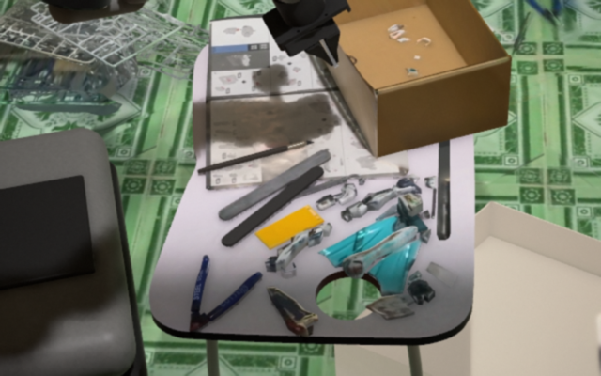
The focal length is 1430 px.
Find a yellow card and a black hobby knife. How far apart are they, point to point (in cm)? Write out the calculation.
Yellow card: at (274, 234), depth ≈ 184.3 cm
Black hobby knife: at (234, 162), depth ≈ 194.0 cm
Difference in the image plane ≈ 11.0 cm
Depth difference = 194.0 - 184.3 = 9.7 cm
Total distance = √(difference in the image plane² + depth difference²) = √(11.0² + 9.7²) = 14.7 cm
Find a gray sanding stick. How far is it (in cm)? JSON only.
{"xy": [317, 160], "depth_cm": 193.6}
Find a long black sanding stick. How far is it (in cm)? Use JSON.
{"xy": [237, 231], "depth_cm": 184.9}
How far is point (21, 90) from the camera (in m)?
2.513
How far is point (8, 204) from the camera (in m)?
2.079
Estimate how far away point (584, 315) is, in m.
2.059
